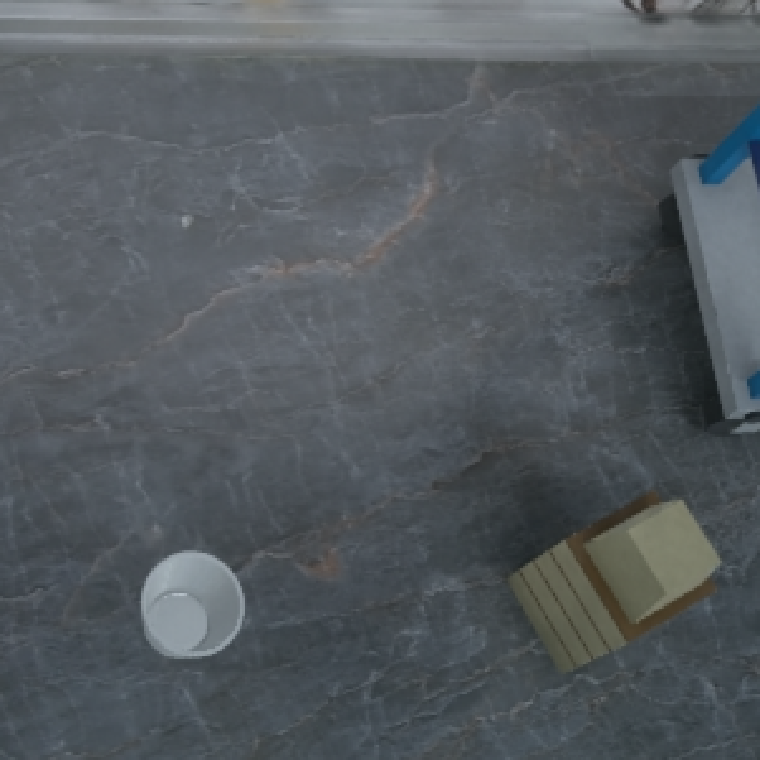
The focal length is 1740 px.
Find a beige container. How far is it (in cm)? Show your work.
Pixel: (622, 579)
Endpoints: (611, 514), (672, 616)
Apparent size = sqrt((672 - 611)^2 + (616 - 514)^2) = 119 px
Physical size ≈ 4.9 cm
Depth = focal length * physical size / apparent size = 1740 * 4.9 / 119 = 71.6 cm
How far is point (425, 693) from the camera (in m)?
0.80
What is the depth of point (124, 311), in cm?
85.3
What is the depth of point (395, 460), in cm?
84.3
